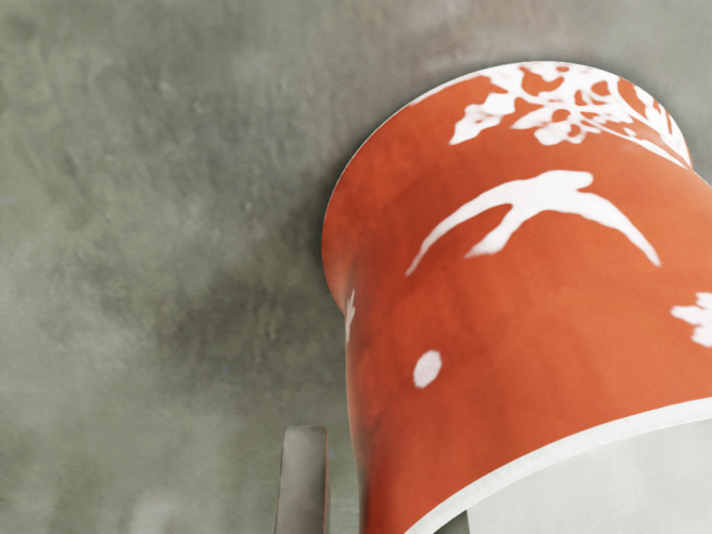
Prompt: Should the jaws be shifted right to match up with pixel x=629, y=249? Return a boolean.
Response: True

Prompt: Quick one: fingertip distance to pixel x=333, y=432?
Response: 99 millimetres.

Prompt: With 30 millimetres more along my pointing direction, would I still be short of pixel x=67, y=261? Return a boolean.
Response: True

